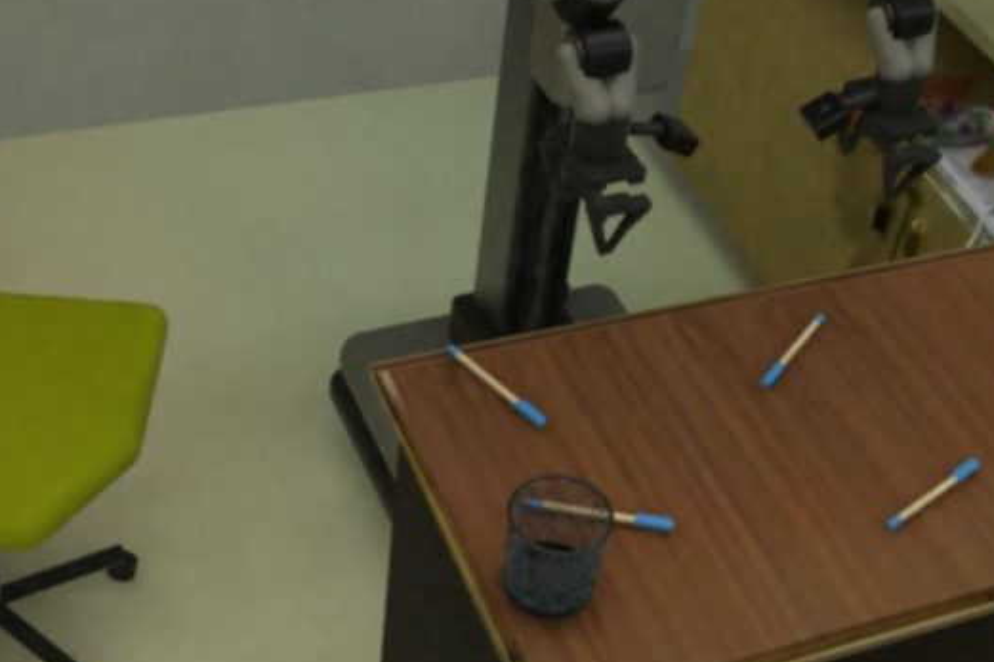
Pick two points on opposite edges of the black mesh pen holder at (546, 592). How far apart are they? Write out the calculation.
Real size ≈ 8.6 cm
Edges: (505, 543), (604, 550)
Size in the image = √((604 - 505)² + (550 - 543)²) = 99 px
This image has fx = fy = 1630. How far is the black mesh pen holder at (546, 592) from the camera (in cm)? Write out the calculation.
Depth = focal length × real size / size in the image = 1630 × 8.6 / 99 = 141.6 cm
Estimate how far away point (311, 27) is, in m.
3.175
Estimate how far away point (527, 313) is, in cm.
238.5
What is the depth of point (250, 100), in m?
3.232
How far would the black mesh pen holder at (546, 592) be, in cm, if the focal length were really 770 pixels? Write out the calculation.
Depth = focal length × real size / size in the image = 770 × 8.6 / 99 = 66.9 cm
